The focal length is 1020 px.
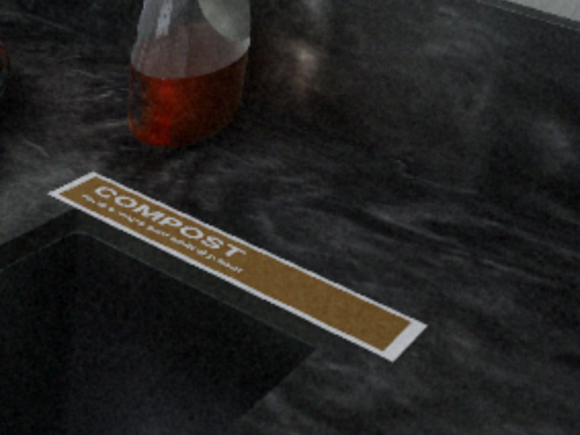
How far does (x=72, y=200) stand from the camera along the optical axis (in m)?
0.487

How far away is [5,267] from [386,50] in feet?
0.784

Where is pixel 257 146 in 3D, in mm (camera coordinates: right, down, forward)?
(-18, -40, 567)

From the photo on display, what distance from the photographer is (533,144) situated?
0.536 m

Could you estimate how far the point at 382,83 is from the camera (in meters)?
0.570

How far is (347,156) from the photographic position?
572 millimetres

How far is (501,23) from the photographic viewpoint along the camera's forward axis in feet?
1.709

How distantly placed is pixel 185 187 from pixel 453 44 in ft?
0.528

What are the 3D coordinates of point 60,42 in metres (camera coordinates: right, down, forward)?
(-0.152, -0.116, 0.663)

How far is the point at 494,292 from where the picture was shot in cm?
47.0

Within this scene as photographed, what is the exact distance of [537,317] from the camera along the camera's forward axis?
0.458 m

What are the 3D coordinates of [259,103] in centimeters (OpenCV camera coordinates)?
(-1.9, -7.0, 62.0)

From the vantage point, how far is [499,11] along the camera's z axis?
1.703ft

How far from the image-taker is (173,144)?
1.788ft
